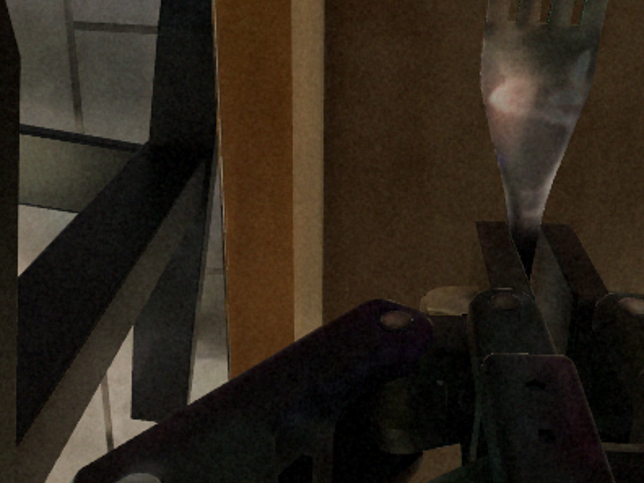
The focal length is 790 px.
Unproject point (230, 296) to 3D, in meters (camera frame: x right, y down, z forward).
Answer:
(-0.024, 0.015, 0.213)

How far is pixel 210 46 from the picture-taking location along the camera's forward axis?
0.804 m

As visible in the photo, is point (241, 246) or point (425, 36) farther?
point (425, 36)

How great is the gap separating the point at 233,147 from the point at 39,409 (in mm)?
286

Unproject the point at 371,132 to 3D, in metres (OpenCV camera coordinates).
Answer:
(0.022, -0.048, 0.352)

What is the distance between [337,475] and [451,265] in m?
0.261

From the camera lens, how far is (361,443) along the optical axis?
12.9 cm

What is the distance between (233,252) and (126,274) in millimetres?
388

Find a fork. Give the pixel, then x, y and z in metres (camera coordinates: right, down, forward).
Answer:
(532, 95), at (0.042, -0.029, 0.155)

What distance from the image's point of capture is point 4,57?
11.71 inches

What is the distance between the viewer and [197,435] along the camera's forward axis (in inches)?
3.71

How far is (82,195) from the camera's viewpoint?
888 mm

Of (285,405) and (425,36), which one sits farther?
(425,36)

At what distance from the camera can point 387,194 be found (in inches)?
14.28

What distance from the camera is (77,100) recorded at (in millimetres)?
994

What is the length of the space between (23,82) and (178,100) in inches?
10.68

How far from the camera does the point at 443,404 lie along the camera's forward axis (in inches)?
4.84
